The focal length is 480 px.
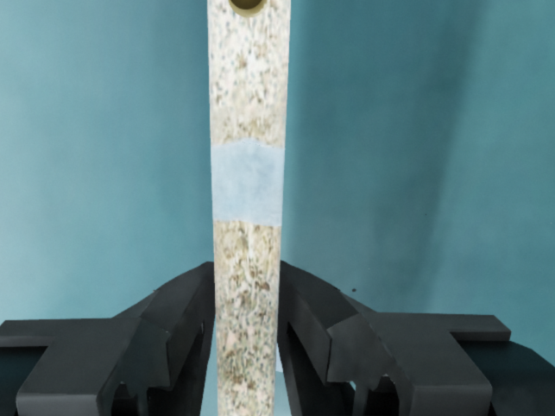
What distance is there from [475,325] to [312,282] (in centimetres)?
5.4

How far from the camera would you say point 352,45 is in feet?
0.57

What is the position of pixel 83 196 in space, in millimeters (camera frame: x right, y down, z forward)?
(-80, -5, 194)

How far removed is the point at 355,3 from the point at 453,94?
2.01 inches

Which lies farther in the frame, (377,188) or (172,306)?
(377,188)

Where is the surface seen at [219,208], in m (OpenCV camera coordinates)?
(-0.013, 0.000, 0.107)

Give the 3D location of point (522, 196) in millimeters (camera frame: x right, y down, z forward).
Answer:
(99, -5, 206)

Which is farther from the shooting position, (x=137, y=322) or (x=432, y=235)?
(x=432, y=235)

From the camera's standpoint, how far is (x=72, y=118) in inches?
7.08

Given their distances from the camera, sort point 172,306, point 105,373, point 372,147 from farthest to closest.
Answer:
point 372,147, point 172,306, point 105,373

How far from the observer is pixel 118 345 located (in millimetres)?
73

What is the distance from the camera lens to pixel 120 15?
165 mm

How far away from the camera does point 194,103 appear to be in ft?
0.59

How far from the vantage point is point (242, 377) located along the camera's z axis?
131 mm

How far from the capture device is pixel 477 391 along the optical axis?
0.221 feet

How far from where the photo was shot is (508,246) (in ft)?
0.71

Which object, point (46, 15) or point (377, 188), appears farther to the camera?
point (377, 188)

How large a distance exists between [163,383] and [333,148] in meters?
0.12

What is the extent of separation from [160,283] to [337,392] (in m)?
0.12

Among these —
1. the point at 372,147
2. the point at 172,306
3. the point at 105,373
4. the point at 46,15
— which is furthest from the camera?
the point at 372,147

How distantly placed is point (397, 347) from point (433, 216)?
0.14 m

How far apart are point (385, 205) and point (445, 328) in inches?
4.98

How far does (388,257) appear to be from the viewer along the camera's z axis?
0.709 feet
